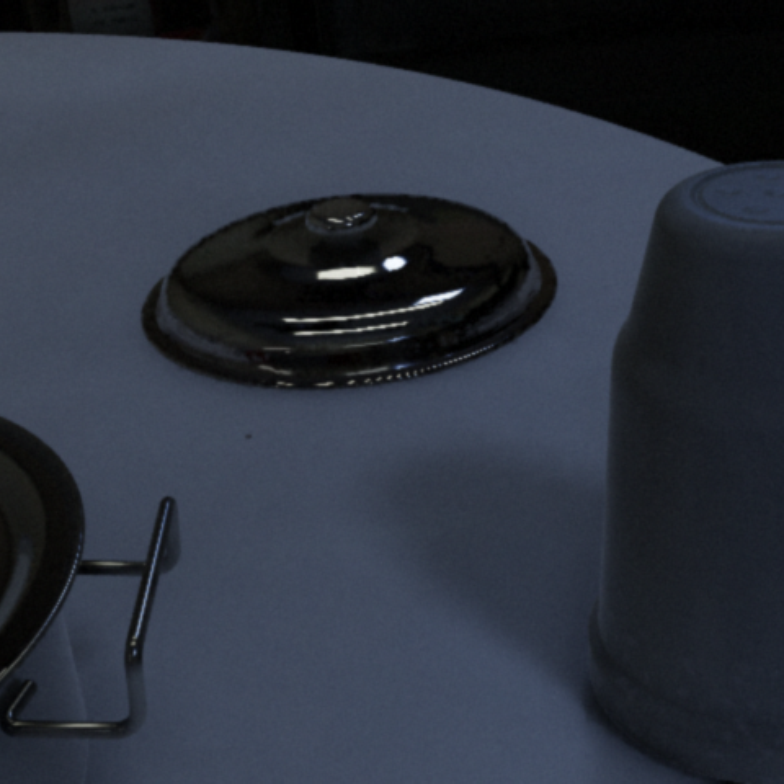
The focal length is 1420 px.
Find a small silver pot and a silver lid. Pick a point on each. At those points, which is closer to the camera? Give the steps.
Small silver pot: pixel (44, 726), depth ≈ 15.6 cm
Silver lid: pixel (294, 268), depth ≈ 30.7 cm
Depths: 15.6 < 30.7
Answer: small silver pot
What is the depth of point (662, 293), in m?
0.165
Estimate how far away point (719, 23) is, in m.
1.533
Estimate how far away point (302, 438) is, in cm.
26.9
